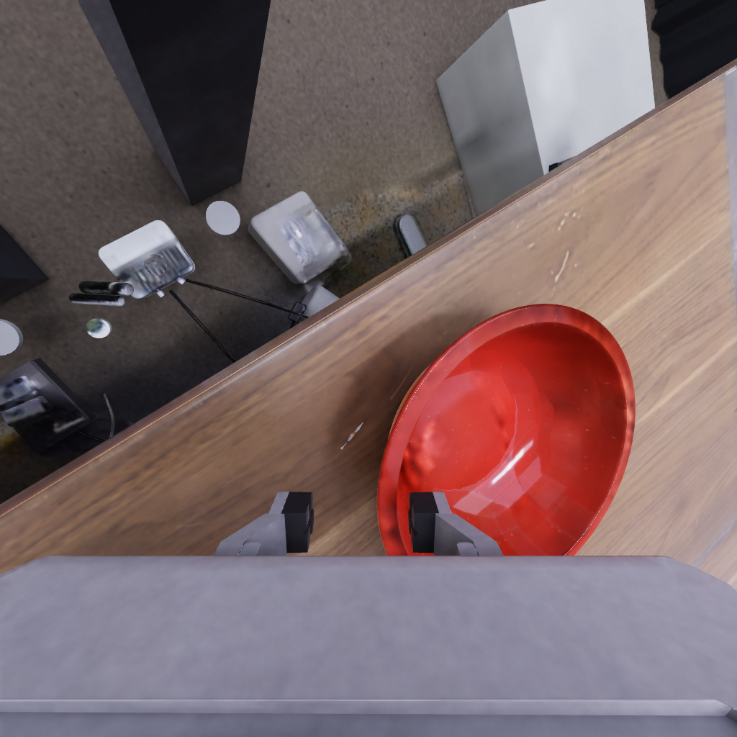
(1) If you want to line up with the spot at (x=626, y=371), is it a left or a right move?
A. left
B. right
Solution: B
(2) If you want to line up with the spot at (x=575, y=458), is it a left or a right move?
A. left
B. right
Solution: B
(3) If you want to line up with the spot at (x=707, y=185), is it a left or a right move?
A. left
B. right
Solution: B
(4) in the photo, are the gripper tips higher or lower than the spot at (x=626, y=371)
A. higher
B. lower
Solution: B
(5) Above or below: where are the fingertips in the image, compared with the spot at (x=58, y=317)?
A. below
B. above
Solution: A
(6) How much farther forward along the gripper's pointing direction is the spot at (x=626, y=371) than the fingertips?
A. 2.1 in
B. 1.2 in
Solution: A
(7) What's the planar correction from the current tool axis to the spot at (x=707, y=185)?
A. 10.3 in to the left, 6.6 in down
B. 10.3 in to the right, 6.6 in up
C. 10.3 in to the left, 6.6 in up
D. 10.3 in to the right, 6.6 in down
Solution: B
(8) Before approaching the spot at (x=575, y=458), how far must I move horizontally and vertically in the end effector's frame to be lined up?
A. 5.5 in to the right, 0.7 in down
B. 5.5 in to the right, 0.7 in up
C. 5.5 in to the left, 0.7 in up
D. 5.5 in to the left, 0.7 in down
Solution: A
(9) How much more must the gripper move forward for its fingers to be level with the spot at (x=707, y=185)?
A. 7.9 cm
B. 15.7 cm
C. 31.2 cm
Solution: B
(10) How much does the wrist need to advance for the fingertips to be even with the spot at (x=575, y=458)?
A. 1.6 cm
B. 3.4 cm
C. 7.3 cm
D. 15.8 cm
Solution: C
